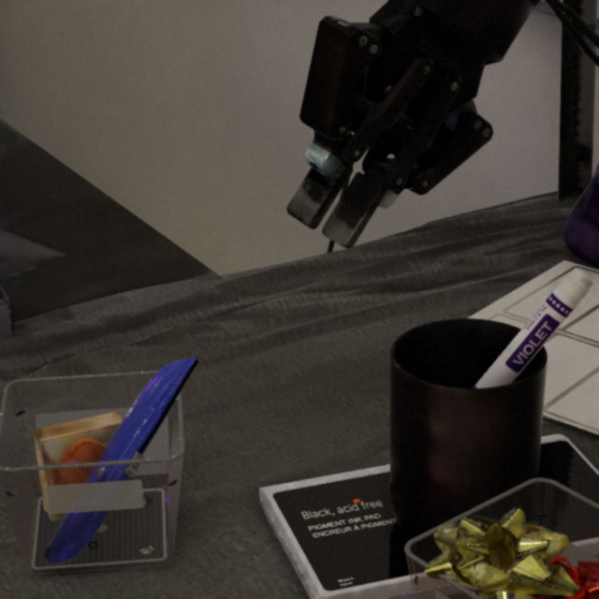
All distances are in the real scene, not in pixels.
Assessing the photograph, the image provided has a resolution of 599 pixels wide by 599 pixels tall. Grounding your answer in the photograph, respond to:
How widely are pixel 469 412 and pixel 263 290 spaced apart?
1.306 ft

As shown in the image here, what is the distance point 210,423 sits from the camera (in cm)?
99.9

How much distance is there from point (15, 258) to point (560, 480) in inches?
20.83

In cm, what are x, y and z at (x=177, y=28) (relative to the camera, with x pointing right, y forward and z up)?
(-16.8, 213.7, 37.3)

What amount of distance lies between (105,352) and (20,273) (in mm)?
173

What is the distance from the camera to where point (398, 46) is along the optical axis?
2.648 ft

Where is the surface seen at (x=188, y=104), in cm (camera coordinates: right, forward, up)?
(-15.4, 216.2, 27.2)

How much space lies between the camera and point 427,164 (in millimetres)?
876

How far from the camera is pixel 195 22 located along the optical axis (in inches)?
82.13

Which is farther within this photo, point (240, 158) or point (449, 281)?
point (240, 158)

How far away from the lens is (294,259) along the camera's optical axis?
6.549ft

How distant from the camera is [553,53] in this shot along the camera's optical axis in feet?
4.77

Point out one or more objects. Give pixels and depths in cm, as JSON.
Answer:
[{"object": "blue elongated strip", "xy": [124, 439], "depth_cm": 86.5}, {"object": "white marker", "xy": [523, 353], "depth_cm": 81.3}, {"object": "gold gift bow", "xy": [490, 555], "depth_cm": 72.9}]

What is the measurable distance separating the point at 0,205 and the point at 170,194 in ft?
3.10

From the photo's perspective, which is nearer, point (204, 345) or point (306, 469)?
point (306, 469)

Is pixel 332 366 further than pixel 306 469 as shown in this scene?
Yes

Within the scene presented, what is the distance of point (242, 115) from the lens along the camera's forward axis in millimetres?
2028

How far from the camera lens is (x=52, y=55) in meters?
2.57
